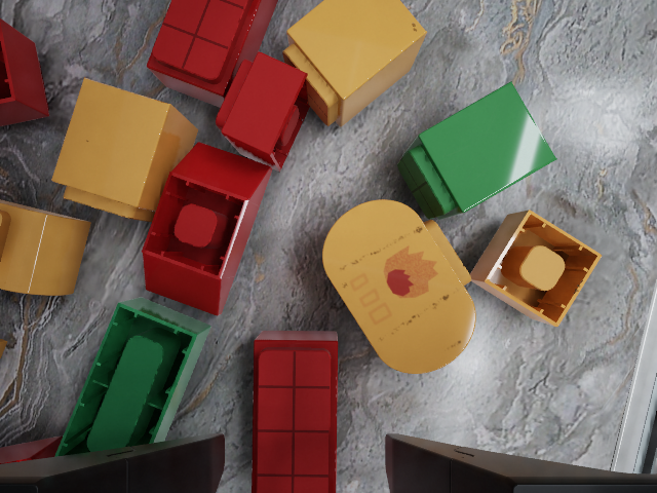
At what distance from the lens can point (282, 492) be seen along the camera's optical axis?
0.149 m

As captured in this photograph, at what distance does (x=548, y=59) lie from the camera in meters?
0.177

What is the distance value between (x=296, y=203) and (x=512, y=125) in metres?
0.088

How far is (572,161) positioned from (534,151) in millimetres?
47

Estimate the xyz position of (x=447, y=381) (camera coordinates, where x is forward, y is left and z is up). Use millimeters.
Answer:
(175, -51, -58)

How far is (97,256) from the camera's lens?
0.577 feet

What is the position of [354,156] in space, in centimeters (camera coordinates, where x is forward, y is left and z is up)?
(17.7, -1.1, 3.9)

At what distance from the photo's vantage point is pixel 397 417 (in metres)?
0.175

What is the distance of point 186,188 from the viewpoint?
16.8cm

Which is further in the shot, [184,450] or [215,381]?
[215,381]

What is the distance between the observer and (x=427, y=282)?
14.3cm

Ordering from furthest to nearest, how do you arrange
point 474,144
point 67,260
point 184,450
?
1. point 67,260
2. point 474,144
3. point 184,450

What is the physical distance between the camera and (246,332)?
0.175 meters

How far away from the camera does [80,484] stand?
0.062 m

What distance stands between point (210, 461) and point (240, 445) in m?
0.072

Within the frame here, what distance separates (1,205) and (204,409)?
11.3 centimetres

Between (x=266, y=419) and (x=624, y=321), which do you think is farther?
(x=624, y=321)

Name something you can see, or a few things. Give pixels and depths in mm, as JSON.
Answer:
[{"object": "green toy brick", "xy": [132, 349], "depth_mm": 152}, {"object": "orange square toy brick", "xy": [547, 273], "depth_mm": 152}, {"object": "yellow round toy brick", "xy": [389, 243], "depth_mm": 143}, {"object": "red toy brick", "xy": [287, 391], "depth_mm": 149}]
